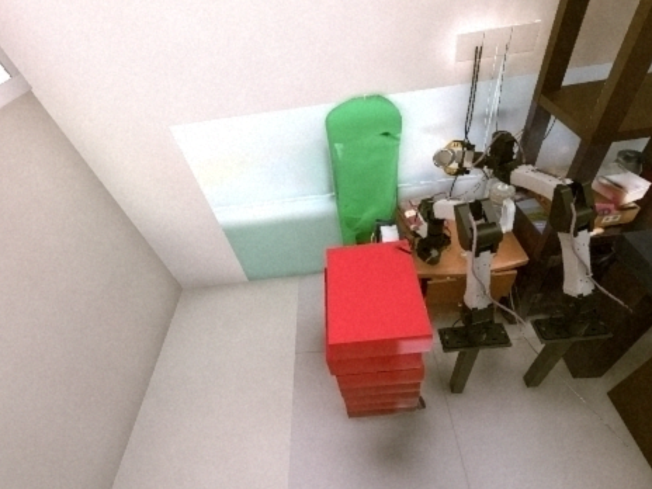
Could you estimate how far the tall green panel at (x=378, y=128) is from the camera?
121.7 cm
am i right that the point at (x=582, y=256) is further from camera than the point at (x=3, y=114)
no
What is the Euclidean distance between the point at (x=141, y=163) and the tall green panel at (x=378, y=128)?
97.5 cm
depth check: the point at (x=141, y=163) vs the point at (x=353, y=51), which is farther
the point at (x=141, y=163)
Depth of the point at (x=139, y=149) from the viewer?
133.1 cm
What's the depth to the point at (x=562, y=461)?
112.5 cm
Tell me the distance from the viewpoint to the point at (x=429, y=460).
119.1 cm
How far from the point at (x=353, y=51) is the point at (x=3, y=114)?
112.9 cm
